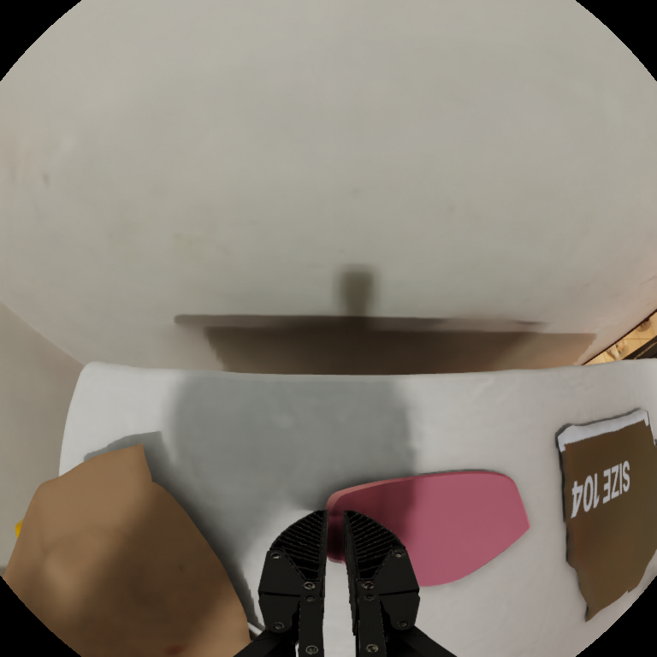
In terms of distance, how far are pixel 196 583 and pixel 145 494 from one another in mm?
71

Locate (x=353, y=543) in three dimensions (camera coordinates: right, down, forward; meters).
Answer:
(0.012, 0.103, 0.108)

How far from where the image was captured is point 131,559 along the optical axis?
0.357ft

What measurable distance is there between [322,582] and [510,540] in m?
0.169

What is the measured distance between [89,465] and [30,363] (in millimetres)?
1057

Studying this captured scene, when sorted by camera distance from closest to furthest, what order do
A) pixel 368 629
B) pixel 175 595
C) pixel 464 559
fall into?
pixel 368 629 < pixel 175 595 < pixel 464 559

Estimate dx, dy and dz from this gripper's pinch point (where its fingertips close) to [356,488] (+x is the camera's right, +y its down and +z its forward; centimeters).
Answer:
(1.4, -1.3, 2.6)

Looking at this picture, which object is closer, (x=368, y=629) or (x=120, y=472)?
(x=368, y=629)

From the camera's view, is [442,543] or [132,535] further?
[442,543]

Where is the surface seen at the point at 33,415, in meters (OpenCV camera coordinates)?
(-1.119, 0.330, 0.616)

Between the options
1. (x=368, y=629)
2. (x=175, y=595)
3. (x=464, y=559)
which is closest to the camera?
(x=368, y=629)

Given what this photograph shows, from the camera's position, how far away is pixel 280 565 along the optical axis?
0.299ft

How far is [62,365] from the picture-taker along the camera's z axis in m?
0.809

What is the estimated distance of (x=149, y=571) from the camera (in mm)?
110

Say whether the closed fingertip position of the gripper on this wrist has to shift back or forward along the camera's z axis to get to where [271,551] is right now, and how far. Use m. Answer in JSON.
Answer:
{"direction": "back", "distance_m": 0.040}

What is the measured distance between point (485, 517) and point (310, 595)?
0.156m

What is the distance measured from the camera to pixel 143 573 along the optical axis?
0.107 metres

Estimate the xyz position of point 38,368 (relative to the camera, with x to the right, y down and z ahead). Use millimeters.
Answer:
(-1115, 153, 668)

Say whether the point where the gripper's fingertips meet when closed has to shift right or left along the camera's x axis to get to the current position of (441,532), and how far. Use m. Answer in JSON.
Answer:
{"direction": "right", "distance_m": 0.077}

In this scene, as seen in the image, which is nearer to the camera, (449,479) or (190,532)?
(190,532)

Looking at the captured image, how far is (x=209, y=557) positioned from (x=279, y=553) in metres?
0.082

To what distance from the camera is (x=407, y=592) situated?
0.239ft

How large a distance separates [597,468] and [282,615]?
28.9cm

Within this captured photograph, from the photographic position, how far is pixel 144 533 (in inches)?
5.00

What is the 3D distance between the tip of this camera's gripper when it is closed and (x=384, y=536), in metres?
0.038

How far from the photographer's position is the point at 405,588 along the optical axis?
0.074 metres

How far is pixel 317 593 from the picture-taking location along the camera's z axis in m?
0.075
